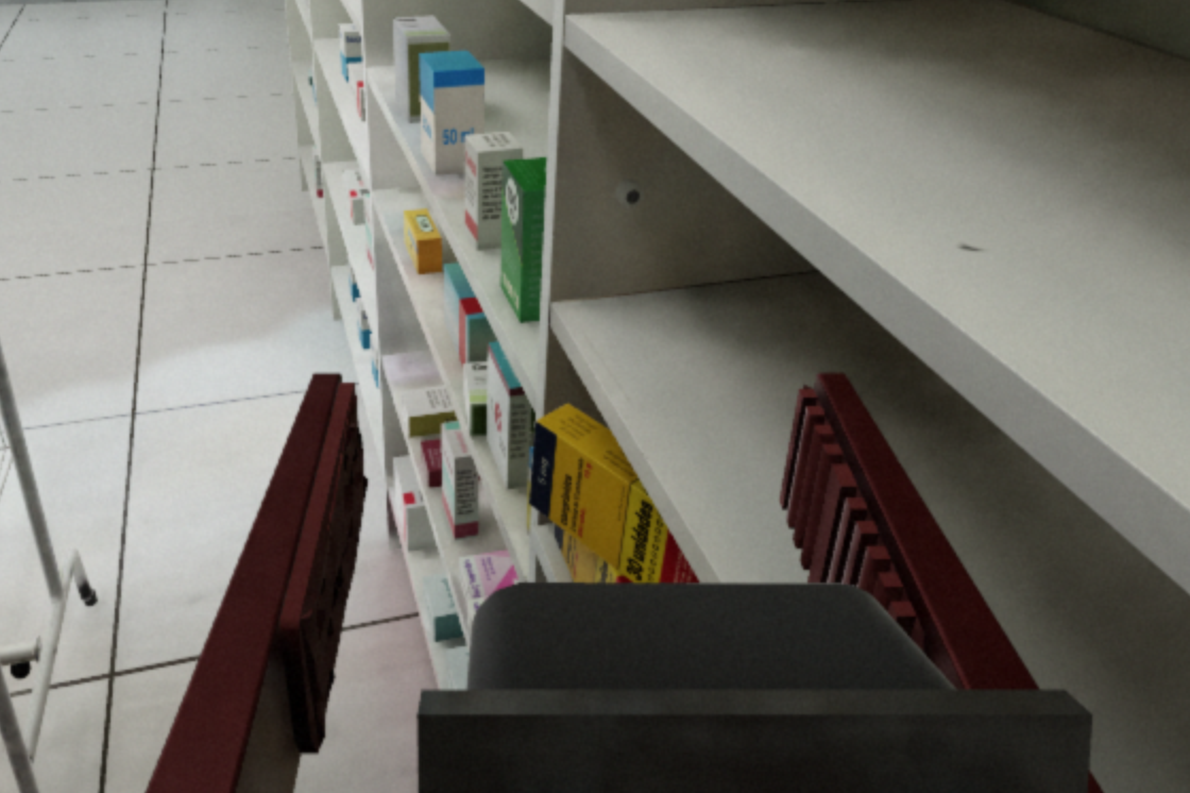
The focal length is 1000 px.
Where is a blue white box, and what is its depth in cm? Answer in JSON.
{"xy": [443, 120], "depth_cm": 79.2}
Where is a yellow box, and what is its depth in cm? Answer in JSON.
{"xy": [423, 241], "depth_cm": 94.8}
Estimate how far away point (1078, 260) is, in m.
0.233
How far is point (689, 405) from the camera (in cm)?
42.3
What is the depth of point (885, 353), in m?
0.461
